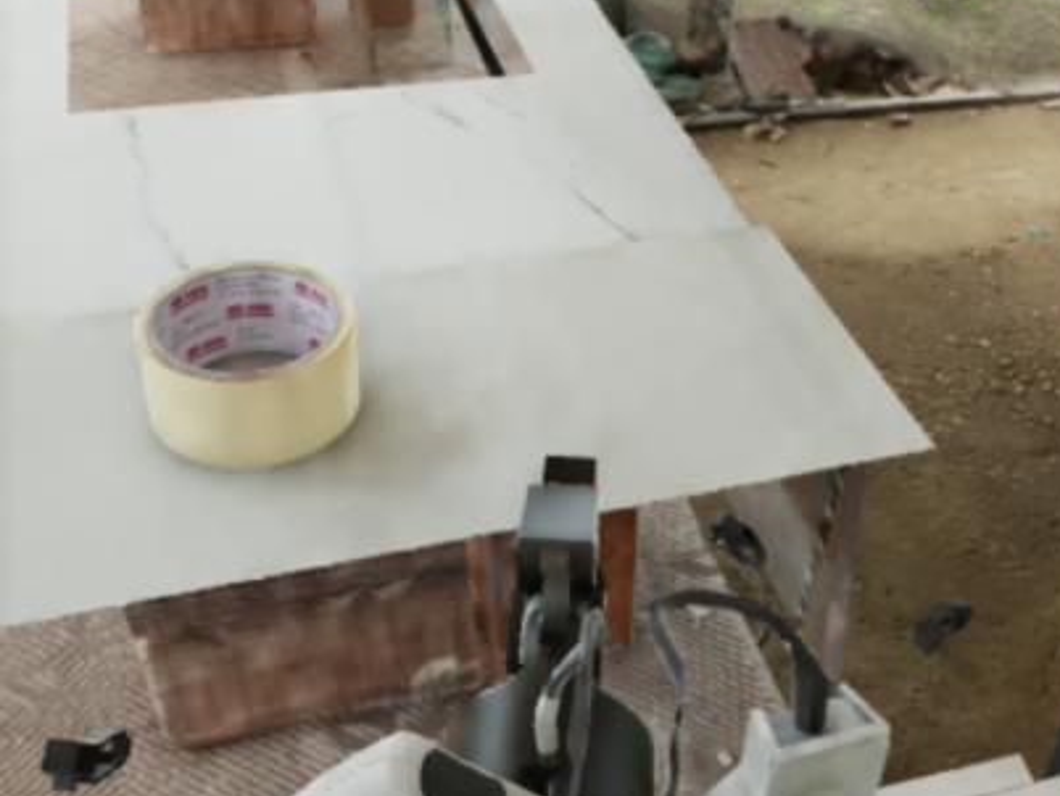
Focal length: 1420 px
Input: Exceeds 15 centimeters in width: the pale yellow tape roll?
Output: no
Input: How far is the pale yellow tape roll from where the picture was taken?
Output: 59.3 centimeters
